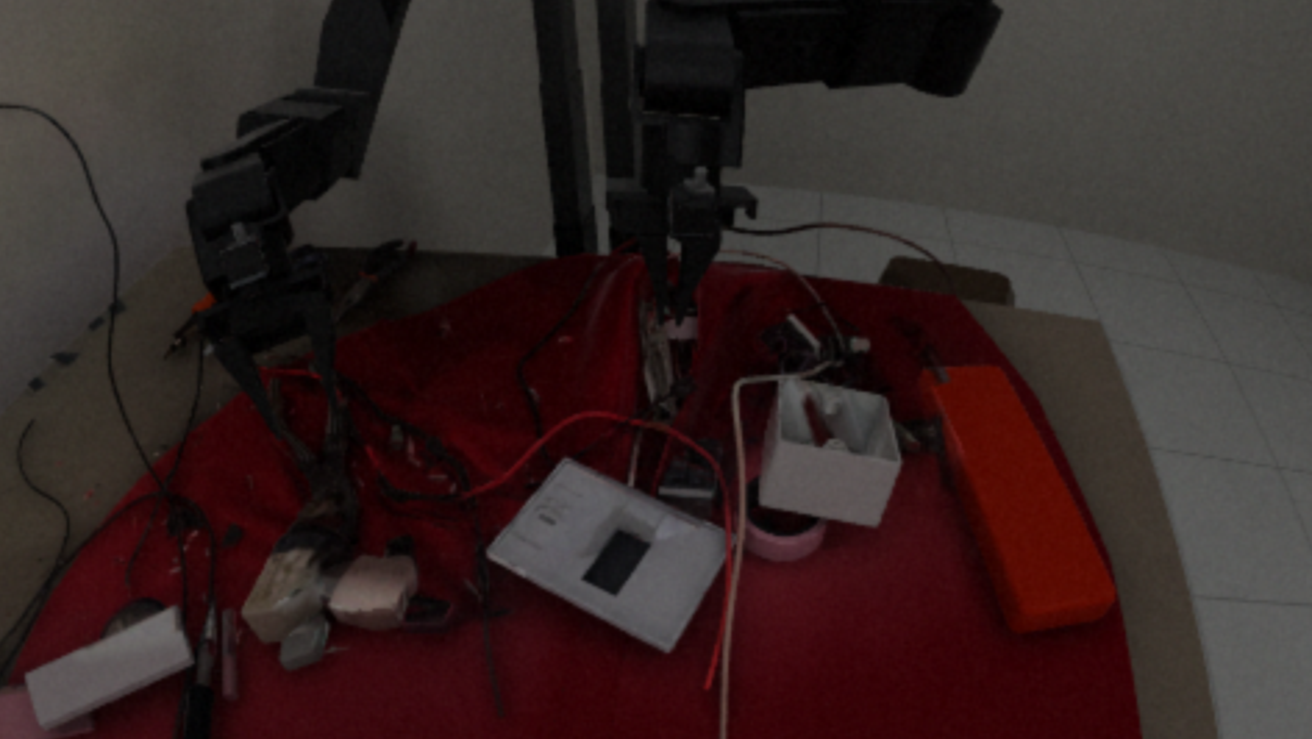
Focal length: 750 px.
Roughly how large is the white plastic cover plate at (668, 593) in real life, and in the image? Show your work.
Real size ~ 12.5 cm
Edge pixels: (527, 503), (703, 596)
Size in the image = sqrt((703 - 527)**2 + (596 - 503)**2) = 199 px
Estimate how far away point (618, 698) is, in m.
0.395
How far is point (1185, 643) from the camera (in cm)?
37.1
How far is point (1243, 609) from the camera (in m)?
1.148
